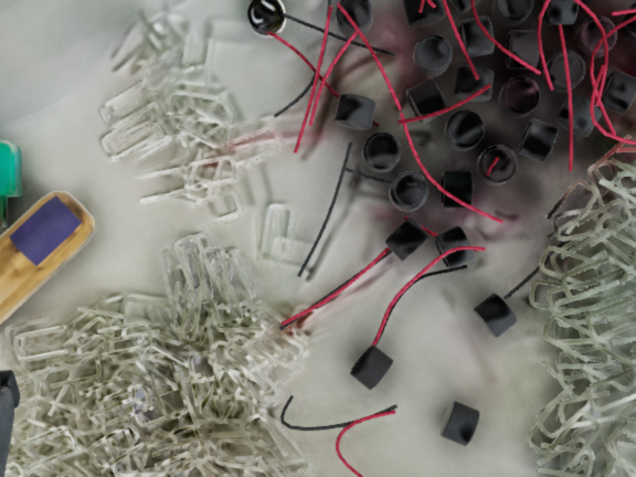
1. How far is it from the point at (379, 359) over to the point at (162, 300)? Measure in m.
Taking depth into account, the point at (379, 359) and the point at (162, 300) are 0.069 metres apart.
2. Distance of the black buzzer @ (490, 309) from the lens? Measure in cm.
Measured from the camera, the black buzzer @ (490, 309) is 30.2 centimetres away.
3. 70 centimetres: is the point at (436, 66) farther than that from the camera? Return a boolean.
False
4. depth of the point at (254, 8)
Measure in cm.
Seen from the camera, the point at (254, 8) lies at a depth of 31.3 centimetres.
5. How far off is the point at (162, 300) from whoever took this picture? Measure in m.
The distance between the lens and the point at (162, 300) is 0.311 metres.
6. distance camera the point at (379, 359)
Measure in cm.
The range from the camera to the point at (379, 359) is 30.2 centimetres.
